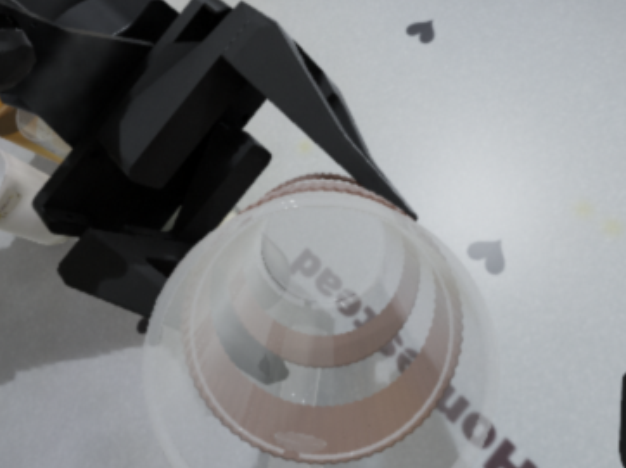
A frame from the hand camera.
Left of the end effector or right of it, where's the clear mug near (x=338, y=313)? Right.
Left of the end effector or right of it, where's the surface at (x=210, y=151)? Left.
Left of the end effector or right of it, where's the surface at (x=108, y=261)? Left.
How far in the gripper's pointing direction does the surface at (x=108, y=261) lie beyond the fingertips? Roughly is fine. Approximately 9 cm.
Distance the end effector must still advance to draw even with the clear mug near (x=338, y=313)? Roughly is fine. Approximately 13 cm.
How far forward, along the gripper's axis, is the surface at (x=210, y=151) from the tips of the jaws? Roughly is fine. Approximately 14 cm.
